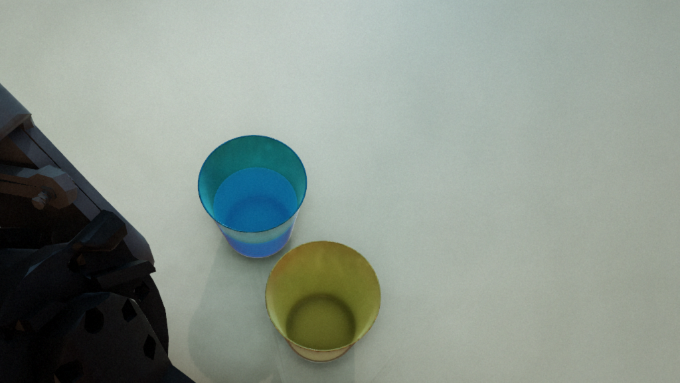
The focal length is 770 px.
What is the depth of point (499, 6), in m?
0.726
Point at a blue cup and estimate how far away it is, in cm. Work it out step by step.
Pixel: (248, 173)
Edges: (224, 143), (289, 238)
Size in the image = sqrt((289 - 224)**2 + (238 - 143)**2) = 115 px
True size ~ 8.7 cm
Distance from the camera = focal length * true size / size in the image = 770 * 8.7 / 115 = 58.3 cm
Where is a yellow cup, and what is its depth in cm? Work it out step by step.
Pixel: (340, 303)
Edges: (283, 255), (360, 338)
Size in the image = sqrt((360 - 283)**2 + (338 - 255)**2) = 113 px
True size ~ 8.1 cm
Distance from the camera = focal length * true size / size in the image = 770 * 8.1 / 113 = 55.2 cm
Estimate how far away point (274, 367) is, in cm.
57.0
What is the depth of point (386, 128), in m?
0.663
